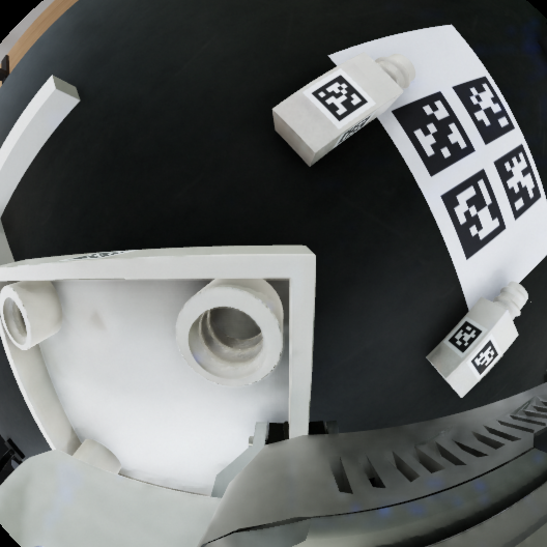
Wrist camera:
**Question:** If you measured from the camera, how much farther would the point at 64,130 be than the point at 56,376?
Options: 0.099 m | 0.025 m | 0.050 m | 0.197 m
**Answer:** 0.025 m

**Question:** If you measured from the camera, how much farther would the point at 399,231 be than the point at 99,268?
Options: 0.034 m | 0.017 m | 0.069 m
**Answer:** 0.069 m

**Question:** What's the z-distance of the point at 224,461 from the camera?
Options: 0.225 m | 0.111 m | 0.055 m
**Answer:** 0.111 m

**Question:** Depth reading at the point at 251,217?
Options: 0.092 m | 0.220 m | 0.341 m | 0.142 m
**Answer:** 0.142 m

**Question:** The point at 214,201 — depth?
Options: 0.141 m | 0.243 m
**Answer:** 0.141 m

